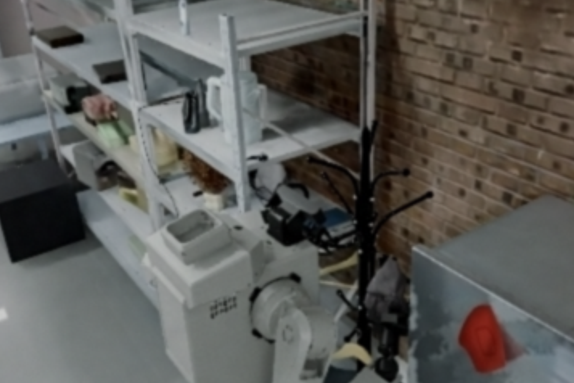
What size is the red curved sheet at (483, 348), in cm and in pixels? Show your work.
Physical size ≈ 15.3 cm
Edges: (471, 311), (491, 371)
Size in the image = √((491 − 471)² + (371 − 311)²) = 63 px
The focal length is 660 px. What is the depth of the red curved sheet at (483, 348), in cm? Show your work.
Distance = focal length × physical size / size in the image = 660 × 15.3 / 63 = 160.3 cm
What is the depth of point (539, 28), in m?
1.898
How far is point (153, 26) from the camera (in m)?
2.641
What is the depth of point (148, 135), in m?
3.170
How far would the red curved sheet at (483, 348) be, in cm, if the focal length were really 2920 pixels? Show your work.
Distance = focal length × physical size / size in the image = 2920 × 15.3 / 63 = 709.1 cm
